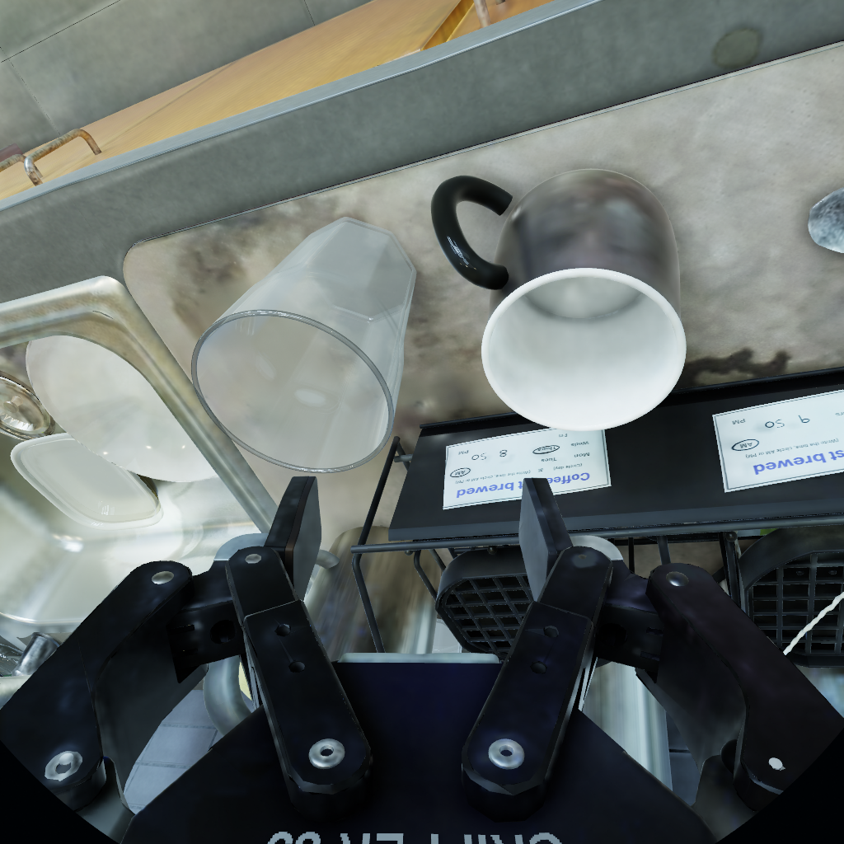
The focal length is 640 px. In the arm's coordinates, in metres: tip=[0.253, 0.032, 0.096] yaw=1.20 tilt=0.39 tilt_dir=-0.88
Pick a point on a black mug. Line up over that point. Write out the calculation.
Black mug: at (585, 272)
Where the gripper would land: (493, 215)
Error right in the picture ≈ 0.043 m
Error up in the picture ≈ 0.027 m (as if seen from straight overhead; perspective puts the point's pixel below the landing spot)
Picture right, in the arm's axes = (cos(yaw), sin(yaw)) = (cos(1.20), sin(1.20)) = (0.362, 0.932)
Picture up, in the arm's axes = (-sin(yaw), cos(yaw)) = (-0.932, 0.362)
Move = error right × picture right + error up × picture up = 0.043 × (0.362, 0.932) + 0.027 × (-0.932, 0.362) = (-0.010, 0.050) m
New position = tip + move = (0.253, 0.032) + (-0.010, 0.050) = (0.243, 0.082) m
Length of the move = √((-0.010)² + 0.050²) = 0.051 m
Lined up to begin with (within 0.02 m)? 0.051 ≥ 0.02, so no
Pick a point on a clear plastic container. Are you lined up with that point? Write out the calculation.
Clear plastic container: at (316, 399)
Where the gripper would land: (493, 215)
Error right in the picture ≈ -0.080 m
Error up in the picture ≈ -0.078 m
Picture right, in the arm's axes = (cos(yaw), sin(yaw)) = (cos(1.20), sin(1.20)) = (0.362, 0.932)
Picture up, in the arm's axes = (-sin(yaw), cos(yaw)) = (-0.932, 0.362)
Move = error right × picture right + error up × picture up = -0.080 × (0.362, 0.932) + (-0.078) × (-0.932, 0.362) = (0.044, -0.103) m
New position = tip + move = (0.253, 0.032) + (0.044, -0.103) = (0.297, -0.071) m
Length of the move = √(0.044² + (-0.103)²) = 0.112 m
Lined up (within 0.02 m)? 0.112 ≥ 0.02, so no
